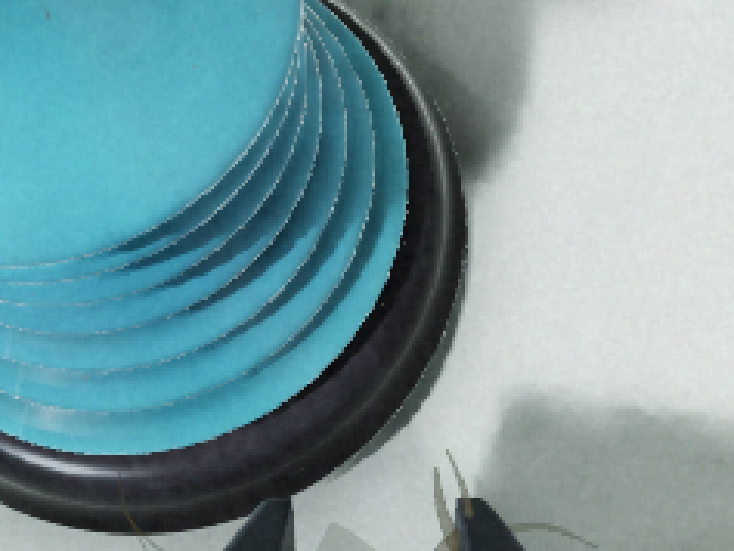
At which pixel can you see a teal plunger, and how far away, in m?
(106, 159), 0.106 m

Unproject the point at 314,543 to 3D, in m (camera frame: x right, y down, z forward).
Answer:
(-0.008, 0.041, 0.168)

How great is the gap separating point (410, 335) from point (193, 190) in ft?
0.207

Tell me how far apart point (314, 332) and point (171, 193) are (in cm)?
4.9

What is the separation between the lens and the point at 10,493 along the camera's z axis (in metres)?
0.165

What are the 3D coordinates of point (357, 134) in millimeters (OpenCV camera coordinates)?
(-1, -20, 155)

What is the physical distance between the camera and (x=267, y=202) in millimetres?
135

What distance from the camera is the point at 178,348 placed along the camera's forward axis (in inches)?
5.50

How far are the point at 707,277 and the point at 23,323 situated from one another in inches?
3.60

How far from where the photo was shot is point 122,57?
4.08 inches

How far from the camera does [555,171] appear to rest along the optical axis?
171mm

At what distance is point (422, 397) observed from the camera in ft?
0.584

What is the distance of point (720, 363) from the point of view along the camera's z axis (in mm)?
150

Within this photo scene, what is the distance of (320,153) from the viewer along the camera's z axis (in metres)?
0.146

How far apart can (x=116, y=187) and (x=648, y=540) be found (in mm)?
89
